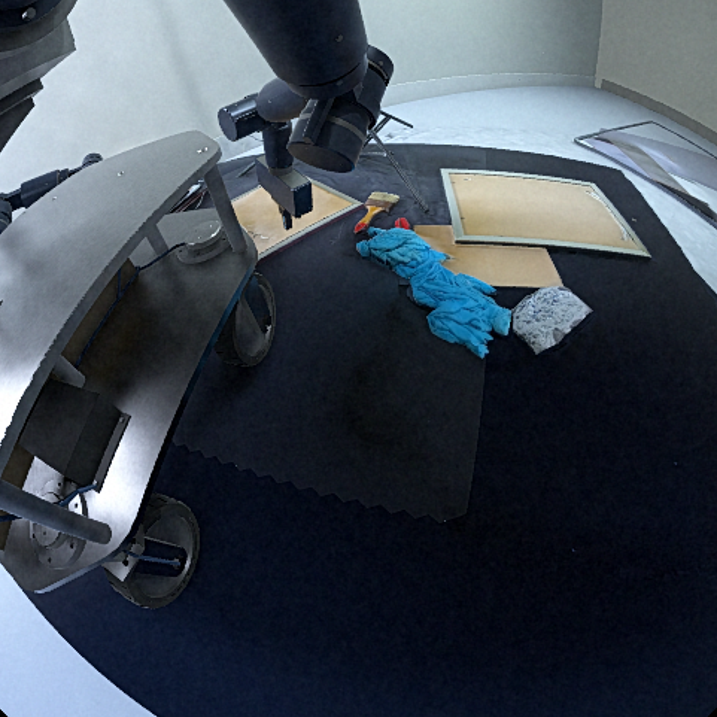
Would you say the brown cardboard sheet at pixel (482,263) is behind pixel (565,173), depth-wise, from the camera's view?
no
Would you say the blue rag at pixel (474,318) is behind the paint brush at pixel (388,200), depth-wise, from the camera's view?
no
Would you say pixel (191,57) is behind the crumpled turquoise rag at pixel (379,249), depth-wise, from the camera's view?
yes
Would you say the black tripod stand at pixel (374,136) is behind pixel (169,540), depth-wise, from the camera's view?
yes
